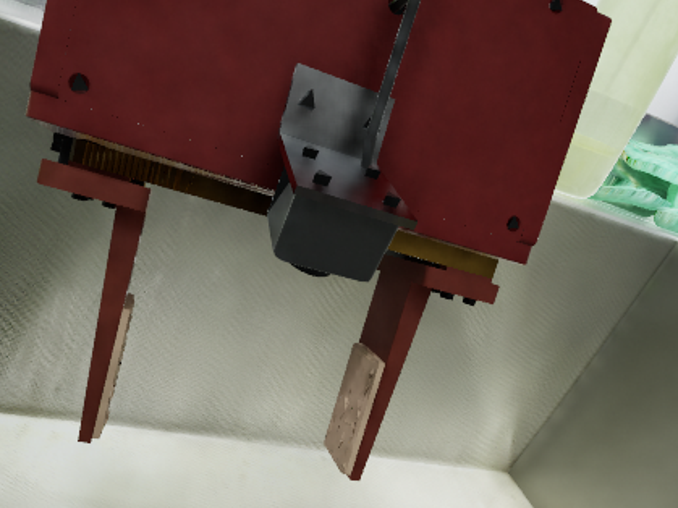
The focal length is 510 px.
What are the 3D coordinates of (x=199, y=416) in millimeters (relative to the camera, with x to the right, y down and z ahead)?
(-104, 121, 357)

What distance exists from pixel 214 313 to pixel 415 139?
0.22 meters

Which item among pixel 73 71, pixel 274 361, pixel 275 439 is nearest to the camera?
pixel 73 71

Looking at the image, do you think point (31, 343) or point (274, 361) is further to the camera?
point (274, 361)

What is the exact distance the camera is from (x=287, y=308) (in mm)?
342

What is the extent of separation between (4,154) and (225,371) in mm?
191

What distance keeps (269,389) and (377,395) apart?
0.22 m

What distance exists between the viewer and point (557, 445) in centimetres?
44.6

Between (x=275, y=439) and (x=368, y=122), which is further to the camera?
(x=275, y=439)

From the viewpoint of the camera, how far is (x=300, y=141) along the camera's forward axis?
0.13m

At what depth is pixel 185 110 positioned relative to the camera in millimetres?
122

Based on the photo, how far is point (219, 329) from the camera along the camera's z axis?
33.4cm

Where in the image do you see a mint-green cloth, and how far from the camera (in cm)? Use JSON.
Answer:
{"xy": [641, 164], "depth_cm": 44.1}

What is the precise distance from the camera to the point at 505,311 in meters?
0.40

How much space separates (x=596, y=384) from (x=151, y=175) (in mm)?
413

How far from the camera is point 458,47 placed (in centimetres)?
14.5

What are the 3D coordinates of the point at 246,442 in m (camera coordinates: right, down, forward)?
(-0.073, 0.147, 0.378)

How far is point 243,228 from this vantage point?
1.022ft
